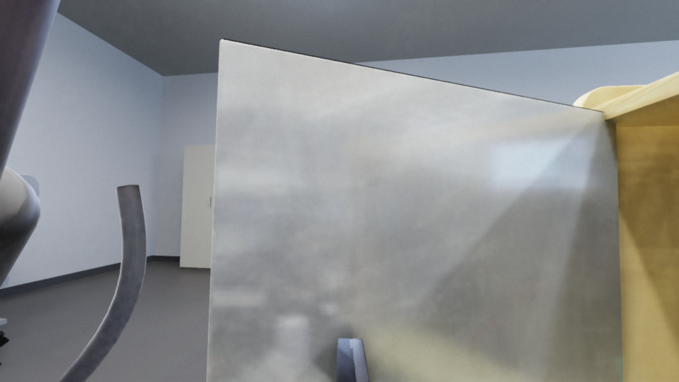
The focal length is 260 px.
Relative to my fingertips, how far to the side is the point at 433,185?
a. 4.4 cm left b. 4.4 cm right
b
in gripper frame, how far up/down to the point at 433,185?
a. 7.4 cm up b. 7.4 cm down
a
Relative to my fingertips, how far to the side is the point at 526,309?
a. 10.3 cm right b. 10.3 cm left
a
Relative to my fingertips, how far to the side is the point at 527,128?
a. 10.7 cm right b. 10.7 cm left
a
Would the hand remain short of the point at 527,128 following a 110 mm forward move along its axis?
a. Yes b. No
b
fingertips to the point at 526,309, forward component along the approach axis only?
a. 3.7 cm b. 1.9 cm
a
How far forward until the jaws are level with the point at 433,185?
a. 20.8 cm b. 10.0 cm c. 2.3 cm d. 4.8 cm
c
